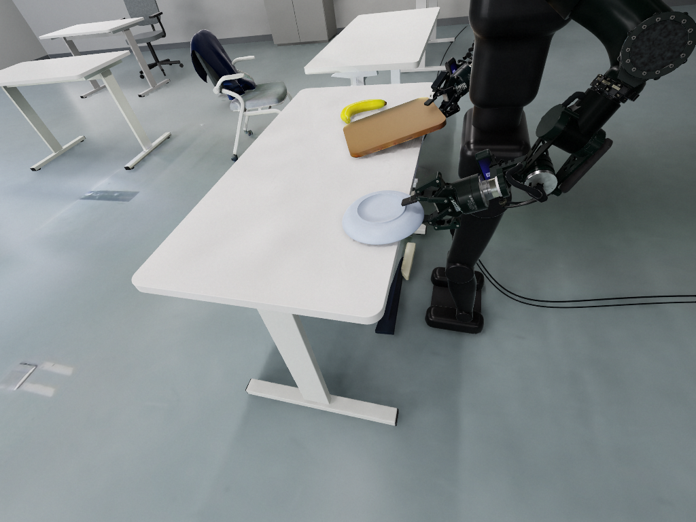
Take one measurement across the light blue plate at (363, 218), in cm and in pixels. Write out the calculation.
Physical size ≈ 19.2 cm
Edges: (342, 217), (423, 217)
Size in the image = 423 - 342 = 81 px
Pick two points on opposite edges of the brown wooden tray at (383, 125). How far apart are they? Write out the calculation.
Physical size ≈ 30.5 cm
Edges: (346, 142), (439, 110)
Size in the image = √((439 - 346)² + (142 - 110)²) = 98 px
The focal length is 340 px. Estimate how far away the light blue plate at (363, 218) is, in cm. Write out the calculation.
Distance = focal length × physical size / size in the image = 340 × 19.2 / 81 = 80.6 cm
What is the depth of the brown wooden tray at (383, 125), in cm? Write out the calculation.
Distance = focal length × physical size / size in the image = 340 × 30.5 / 98 = 105.8 cm
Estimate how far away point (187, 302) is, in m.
1.75
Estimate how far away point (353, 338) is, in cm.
147.2
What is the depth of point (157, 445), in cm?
126.0
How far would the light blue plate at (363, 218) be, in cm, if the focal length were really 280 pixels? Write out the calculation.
Distance = focal length × physical size / size in the image = 280 × 19.2 / 81 = 66.4 cm
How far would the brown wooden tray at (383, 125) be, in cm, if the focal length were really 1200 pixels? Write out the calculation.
Distance = focal length × physical size / size in the image = 1200 × 30.5 / 98 = 373.5 cm
